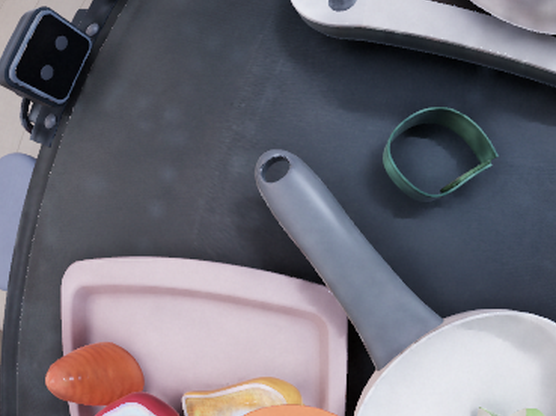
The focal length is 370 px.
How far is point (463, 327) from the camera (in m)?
0.156
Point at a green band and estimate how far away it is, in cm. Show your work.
Position in the image: (485, 148)
Edge pixels: (411, 115), (458, 186)
Size in pixels = √((458 - 411)² + (186 - 115)²) = 85 px
Physical size ≈ 3.7 cm
Distance from the camera = focal length · physical size / size in pixels = 370 · 3.7 / 85 = 16.1 cm
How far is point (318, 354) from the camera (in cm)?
15.9
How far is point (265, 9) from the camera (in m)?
0.176
